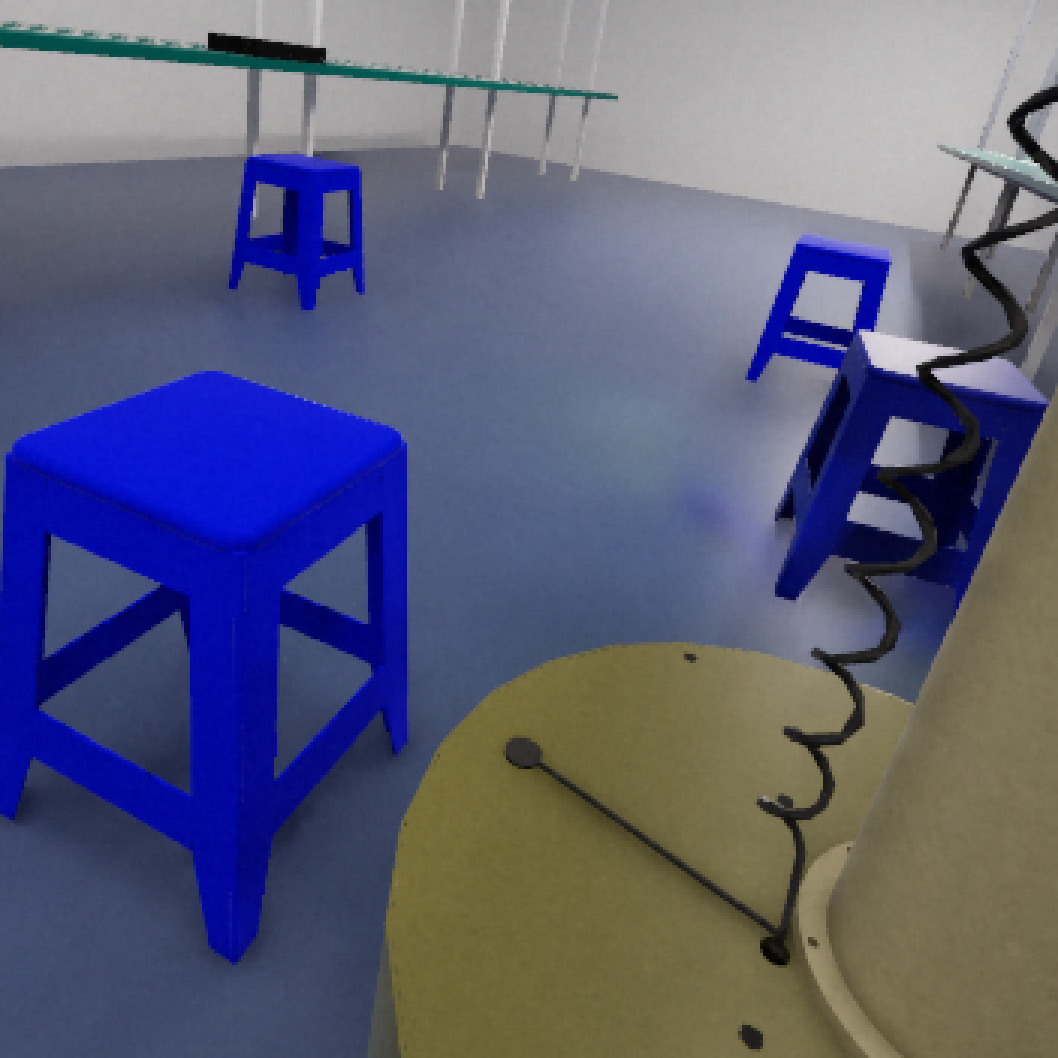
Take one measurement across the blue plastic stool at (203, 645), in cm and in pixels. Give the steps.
Real size ≈ 50.2 cm
Edges: (195, 868), (214, 371)
Size in pixels = √((214 − 195)² + (868 − 371)²) = 497 px
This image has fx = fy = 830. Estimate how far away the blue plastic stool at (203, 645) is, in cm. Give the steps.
Distance from the camera = focal length × real size ÷ size in pixels = 830 × 50.2 ÷ 497 = 83.8 cm
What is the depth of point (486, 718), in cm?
65.4
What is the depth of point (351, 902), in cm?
86.8
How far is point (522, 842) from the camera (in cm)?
55.3
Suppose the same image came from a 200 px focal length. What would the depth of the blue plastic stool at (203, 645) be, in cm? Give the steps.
Distance from the camera = focal length × real size ÷ size in pixels = 200 × 50.2 ÷ 497 = 20.2 cm
